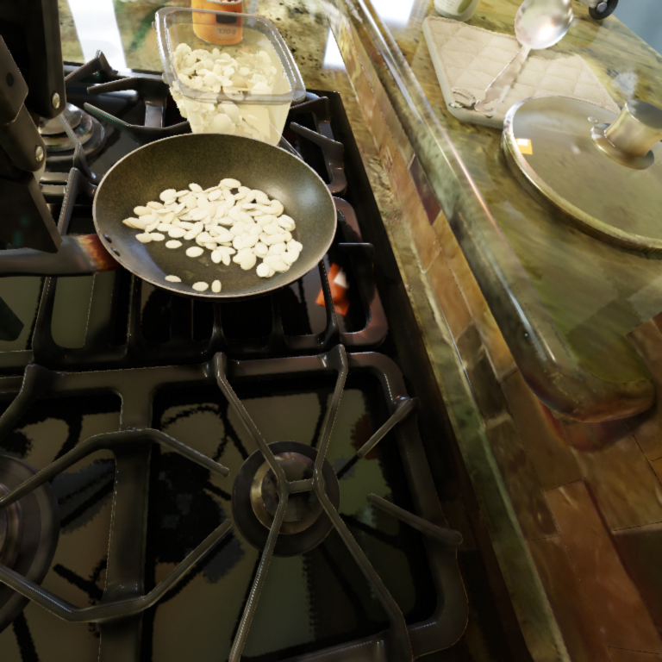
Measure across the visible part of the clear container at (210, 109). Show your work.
Physical span ≈ 14.2 cm
Edges: (162, 63), (305, 86)
Apparent span = √((305 − 162)² + (86 − 63)²) = 145 px
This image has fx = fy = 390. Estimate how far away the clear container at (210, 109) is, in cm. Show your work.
Depth = focal length × physical span ÷ apparent span = 390 × 14.2 ÷ 145 = 38.2 cm
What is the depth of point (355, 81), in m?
0.68
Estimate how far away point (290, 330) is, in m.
0.40
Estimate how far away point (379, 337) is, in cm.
38.2
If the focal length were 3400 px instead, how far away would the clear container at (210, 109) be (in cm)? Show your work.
Depth = focal length × physical span ÷ apparent span = 3400 × 14.2 ÷ 145 = 333.0 cm
